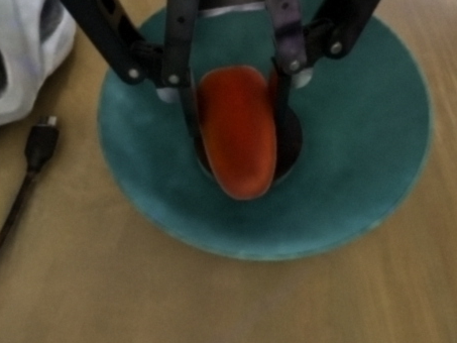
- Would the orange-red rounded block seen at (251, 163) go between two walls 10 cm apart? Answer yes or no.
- Yes.
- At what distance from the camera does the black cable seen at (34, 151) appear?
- Around 20.0 cm.
